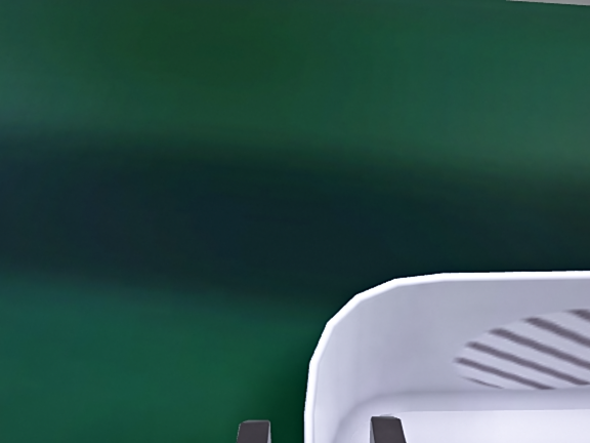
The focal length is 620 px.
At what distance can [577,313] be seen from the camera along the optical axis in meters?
0.212

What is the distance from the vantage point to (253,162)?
14.34 inches

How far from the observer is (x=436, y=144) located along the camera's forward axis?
0.366 meters

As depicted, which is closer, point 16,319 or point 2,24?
point 16,319

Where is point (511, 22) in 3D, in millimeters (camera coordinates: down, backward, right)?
(-135, -418, 147)

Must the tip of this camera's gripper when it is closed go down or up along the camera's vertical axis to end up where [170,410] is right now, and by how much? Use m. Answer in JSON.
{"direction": "down", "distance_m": 0.026}

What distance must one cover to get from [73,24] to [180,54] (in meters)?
0.084

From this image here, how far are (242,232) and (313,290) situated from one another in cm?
5.3

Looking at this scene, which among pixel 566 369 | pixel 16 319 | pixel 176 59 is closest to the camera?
pixel 566 369

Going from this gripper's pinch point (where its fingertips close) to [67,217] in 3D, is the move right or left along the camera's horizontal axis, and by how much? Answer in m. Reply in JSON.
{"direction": "left", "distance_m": 0.134}

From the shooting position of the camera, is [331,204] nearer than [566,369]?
No

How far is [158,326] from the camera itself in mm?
313

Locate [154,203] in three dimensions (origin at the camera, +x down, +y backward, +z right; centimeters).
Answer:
(-1.0, -35.2, -7.9)

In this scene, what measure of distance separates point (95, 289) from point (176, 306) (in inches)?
1.75

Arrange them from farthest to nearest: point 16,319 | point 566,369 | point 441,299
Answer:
point 16,319
point 566,369
point 441,299

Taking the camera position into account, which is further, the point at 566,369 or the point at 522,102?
the point at 522,102

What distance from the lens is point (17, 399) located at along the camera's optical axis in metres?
0.296

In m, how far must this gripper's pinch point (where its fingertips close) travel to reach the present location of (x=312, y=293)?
0.144

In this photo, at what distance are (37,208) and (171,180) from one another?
2.99 inches

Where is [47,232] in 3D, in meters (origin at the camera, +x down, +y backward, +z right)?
(0.006, -0.345, -0.136)

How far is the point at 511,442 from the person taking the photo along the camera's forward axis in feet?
0.896

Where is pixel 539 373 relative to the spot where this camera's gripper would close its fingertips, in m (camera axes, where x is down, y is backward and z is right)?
(0.002, -0.084, 0.096)

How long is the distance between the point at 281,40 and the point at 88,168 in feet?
0.499

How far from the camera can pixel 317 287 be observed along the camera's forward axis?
0.320m

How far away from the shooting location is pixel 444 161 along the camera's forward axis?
359 millimetres

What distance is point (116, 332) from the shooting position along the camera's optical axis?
31.2 cm

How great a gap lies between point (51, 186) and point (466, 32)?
281mm
